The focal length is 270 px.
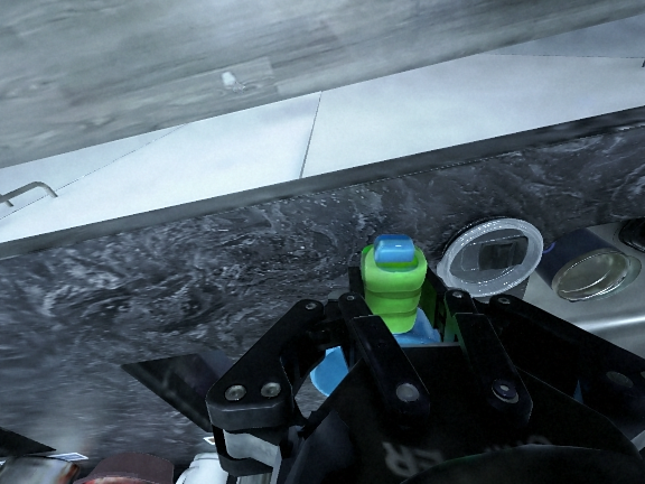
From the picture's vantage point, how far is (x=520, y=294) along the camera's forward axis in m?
0.27

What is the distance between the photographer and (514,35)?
805mm

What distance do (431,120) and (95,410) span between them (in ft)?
2.16

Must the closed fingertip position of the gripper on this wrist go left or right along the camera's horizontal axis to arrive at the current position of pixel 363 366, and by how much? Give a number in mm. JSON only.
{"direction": "left", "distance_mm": 29}

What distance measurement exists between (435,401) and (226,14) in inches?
43.40

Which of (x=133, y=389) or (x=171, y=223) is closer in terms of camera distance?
(x=171, y=223)

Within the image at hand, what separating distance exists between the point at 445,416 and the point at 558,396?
0.03 meters

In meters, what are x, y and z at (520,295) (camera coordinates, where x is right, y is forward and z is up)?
(0.219, 0.274, -0.058)

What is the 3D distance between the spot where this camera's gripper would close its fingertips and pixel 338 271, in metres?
0.10

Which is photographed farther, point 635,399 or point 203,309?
point 203,309

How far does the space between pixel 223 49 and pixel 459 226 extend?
0.99m

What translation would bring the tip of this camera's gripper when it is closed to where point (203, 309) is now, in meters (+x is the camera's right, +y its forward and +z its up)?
(-0.169, 0.132, -0.049)

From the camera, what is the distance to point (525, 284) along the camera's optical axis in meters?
0.26

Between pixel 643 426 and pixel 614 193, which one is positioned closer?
pixel 643 426

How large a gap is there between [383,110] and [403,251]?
381 mm

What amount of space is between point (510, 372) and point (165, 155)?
621 millimetres

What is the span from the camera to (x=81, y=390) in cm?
41.1

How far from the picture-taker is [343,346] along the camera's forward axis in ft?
0.41

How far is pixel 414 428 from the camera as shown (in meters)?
0.07

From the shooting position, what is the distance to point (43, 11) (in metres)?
0.86

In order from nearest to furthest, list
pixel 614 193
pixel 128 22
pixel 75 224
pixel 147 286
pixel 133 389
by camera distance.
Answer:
pixel 614 193 → pixel 147 286 → pixel 75 224 → pixel 133 389 → pixel 128 22

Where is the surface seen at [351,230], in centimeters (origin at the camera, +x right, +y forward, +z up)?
(2.7, 23.3, 1.1)

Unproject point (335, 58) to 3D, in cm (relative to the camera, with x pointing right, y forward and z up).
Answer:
(5.1, 87.6, 60.8)

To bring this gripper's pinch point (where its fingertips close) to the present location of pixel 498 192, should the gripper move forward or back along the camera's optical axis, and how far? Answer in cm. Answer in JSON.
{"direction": "forward", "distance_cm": 3.7}

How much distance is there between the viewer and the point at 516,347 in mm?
115

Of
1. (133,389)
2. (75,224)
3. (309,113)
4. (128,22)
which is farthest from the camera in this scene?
(128,22)

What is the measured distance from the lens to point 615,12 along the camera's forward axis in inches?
29.72
